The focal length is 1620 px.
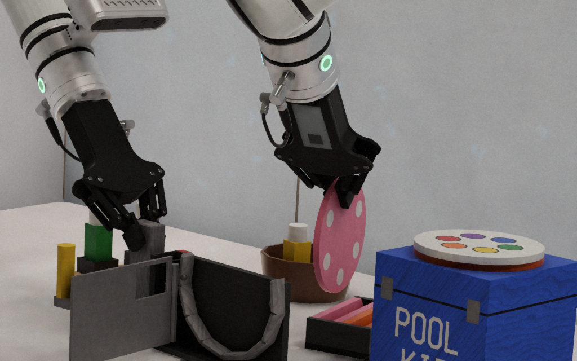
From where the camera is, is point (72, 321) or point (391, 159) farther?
point (391, 159)

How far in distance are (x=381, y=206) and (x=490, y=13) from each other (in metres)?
0.242

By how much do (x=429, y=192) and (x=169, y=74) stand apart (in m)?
0.388

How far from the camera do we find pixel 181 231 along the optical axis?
187.2 centimetres

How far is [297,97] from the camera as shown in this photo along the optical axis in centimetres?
129.3

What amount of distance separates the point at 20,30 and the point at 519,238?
0.500 metres

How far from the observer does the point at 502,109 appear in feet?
5.176

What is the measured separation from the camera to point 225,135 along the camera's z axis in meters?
1.828

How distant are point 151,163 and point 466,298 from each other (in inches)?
14.27

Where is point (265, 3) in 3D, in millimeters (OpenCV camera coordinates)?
(-14, -105, 962)

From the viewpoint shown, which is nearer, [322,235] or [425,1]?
[322,235]

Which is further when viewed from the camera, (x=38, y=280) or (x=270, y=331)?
(x=38, y=280)

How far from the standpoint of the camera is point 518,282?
48.74 inches

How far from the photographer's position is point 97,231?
1.586 m

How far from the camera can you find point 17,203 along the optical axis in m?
1.967

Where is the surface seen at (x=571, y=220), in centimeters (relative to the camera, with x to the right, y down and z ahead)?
(26.9, 3.8, 153.8)

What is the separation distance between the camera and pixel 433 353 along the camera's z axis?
1259 mm
